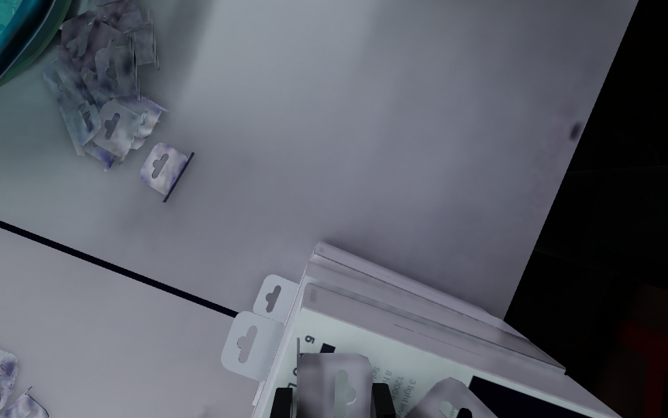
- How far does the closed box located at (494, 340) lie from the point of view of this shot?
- 261 mm.
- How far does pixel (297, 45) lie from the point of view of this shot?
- 390 mm.
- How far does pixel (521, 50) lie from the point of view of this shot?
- 394 mm.
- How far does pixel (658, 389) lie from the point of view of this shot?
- 1017 mm.
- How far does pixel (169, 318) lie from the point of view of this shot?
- 398 mm.
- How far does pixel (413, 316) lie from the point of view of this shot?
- 252 mm.
